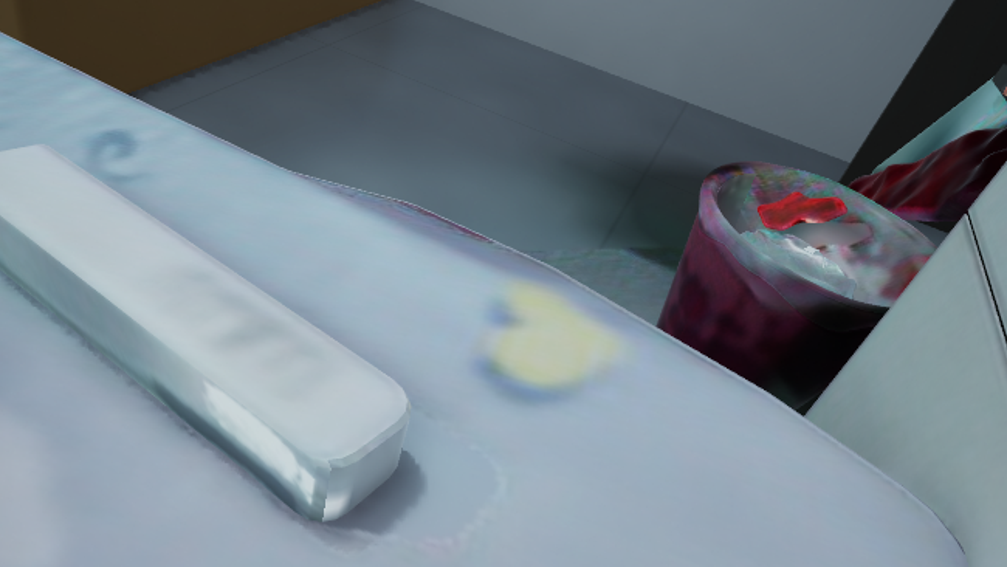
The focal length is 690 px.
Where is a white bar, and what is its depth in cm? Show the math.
Position in the image: (53, 213)
Opposite edges: (123, 370), (215, 259)
Apparent size = sqrt((215 - 123)**2 + (370 - 259)**2) = 144 px
Real size ~ 3.7 cm
Depth = focal length * real size / apparent size = 690 * 3.7 / 144 = 17.7 cm
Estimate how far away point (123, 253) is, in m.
0.187
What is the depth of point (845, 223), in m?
0.939
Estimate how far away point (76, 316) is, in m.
0.186
